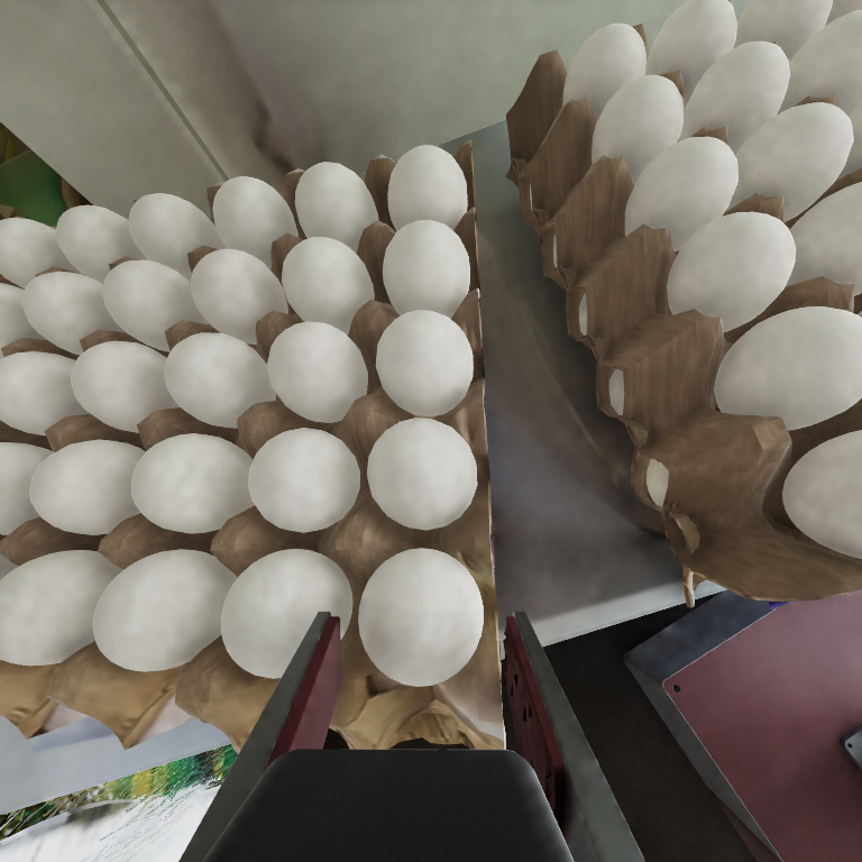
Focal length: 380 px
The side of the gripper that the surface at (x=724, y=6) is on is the right.
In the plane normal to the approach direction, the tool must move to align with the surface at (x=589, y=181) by 0.08 m right and 0.17 m up.
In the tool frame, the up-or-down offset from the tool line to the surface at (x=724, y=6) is 0.26 m up.
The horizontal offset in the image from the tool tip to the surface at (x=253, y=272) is 0.08 m left.
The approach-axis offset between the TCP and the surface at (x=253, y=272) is 0.09 m.
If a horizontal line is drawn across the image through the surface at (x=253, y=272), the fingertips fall below it.
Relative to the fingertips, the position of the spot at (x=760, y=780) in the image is lower.
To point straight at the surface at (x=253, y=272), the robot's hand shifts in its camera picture up.
